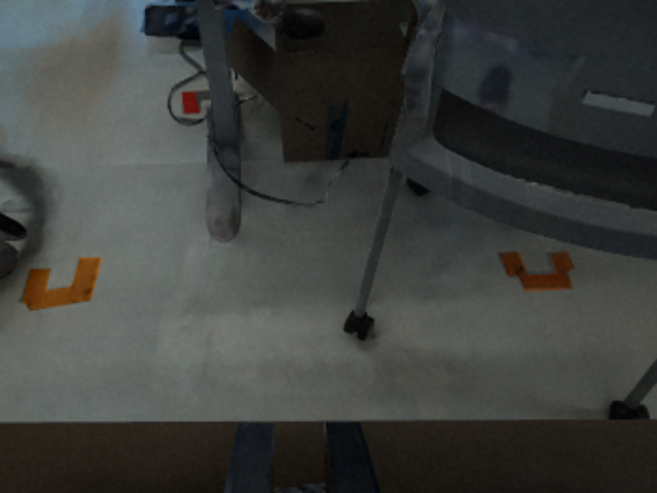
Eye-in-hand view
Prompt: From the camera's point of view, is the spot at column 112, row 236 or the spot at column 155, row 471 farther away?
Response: Looks like the spot at column 112, row 236.

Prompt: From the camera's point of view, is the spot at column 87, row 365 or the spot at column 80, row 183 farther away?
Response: Looks like the spot at column 80, row 183.

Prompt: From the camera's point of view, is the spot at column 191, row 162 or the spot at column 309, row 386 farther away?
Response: Looks like the spot at column 191, row 162.

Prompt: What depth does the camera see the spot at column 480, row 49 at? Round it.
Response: 70cm or so.

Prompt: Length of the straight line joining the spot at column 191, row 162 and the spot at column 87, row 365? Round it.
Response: Roughly 62cm in a straight line.

